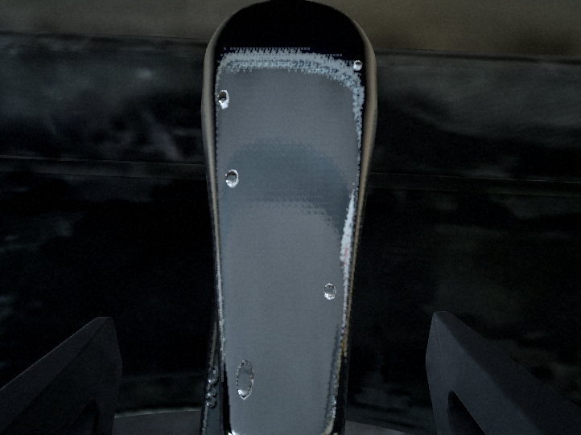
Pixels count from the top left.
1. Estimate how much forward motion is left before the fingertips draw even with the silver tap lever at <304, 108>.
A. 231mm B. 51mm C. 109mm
B.
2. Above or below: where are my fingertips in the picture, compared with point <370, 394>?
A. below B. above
B.
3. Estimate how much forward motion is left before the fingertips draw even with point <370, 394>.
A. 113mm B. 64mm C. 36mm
B.
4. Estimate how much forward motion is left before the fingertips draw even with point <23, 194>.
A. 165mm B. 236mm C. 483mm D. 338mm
A.
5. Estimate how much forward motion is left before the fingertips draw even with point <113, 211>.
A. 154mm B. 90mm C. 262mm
A.
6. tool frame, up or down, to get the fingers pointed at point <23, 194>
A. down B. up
A.
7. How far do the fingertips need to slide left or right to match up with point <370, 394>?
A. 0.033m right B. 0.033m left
A.
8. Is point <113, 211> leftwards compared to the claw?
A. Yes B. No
A.
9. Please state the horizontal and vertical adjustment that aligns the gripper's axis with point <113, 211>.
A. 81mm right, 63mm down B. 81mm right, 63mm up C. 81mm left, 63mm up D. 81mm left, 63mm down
D.
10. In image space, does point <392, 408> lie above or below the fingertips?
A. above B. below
B.
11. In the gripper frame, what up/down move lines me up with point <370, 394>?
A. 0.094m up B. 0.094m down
B.
